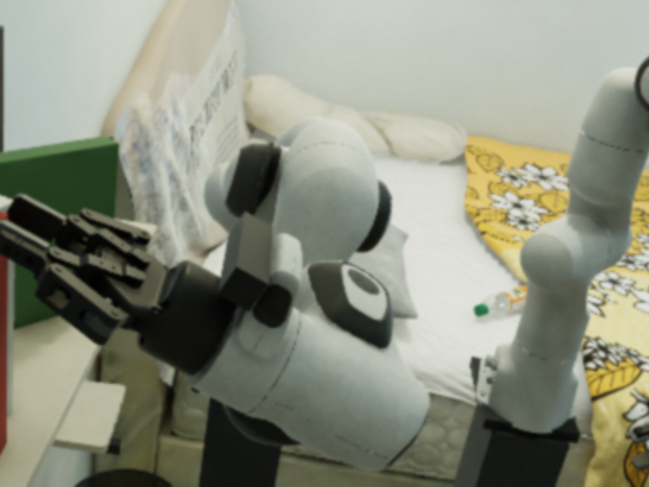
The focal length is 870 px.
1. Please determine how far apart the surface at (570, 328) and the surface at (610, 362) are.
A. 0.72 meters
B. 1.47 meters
A
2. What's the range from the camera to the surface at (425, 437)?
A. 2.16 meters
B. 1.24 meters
A
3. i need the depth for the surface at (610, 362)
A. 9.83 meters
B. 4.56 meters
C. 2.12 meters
C
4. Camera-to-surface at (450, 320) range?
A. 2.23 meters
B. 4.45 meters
A
